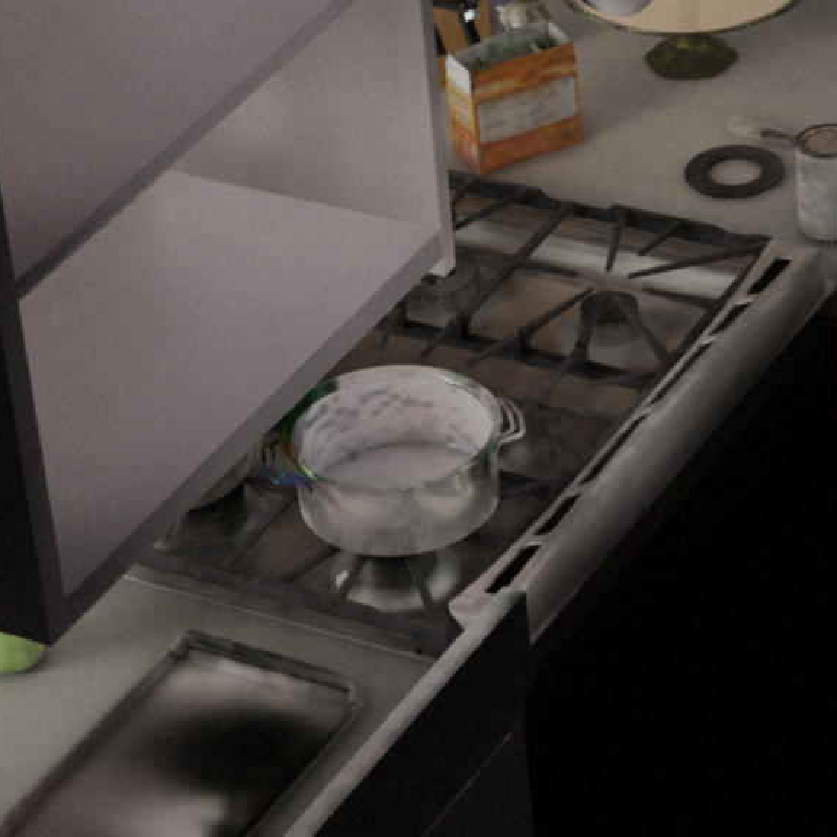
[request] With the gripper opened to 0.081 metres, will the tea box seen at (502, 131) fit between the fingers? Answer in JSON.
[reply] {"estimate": false}
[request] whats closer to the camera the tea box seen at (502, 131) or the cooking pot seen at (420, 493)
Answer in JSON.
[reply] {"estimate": "cooking pot"}
